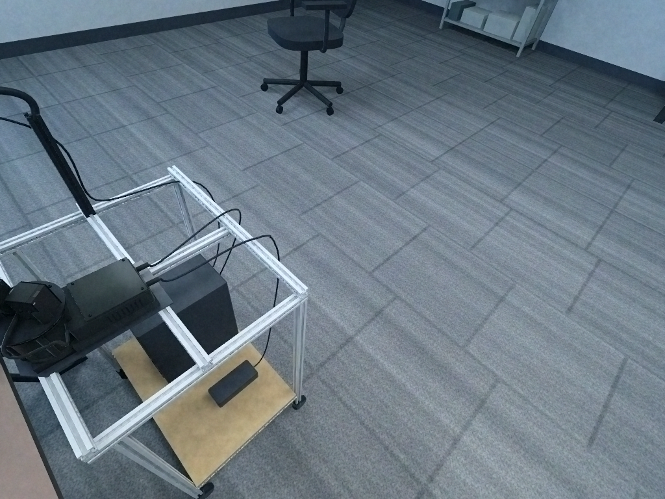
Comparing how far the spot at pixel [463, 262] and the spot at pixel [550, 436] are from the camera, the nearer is the spot at pixel [550, 436].
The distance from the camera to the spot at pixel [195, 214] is 1.77 m.
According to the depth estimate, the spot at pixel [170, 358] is 0.97 m from the camera.
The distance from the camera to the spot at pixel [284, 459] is 1.10 m.
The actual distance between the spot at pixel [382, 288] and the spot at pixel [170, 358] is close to 0.91 m.
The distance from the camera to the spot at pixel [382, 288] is 1.57 m.
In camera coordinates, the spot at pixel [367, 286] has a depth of 1.57 m.
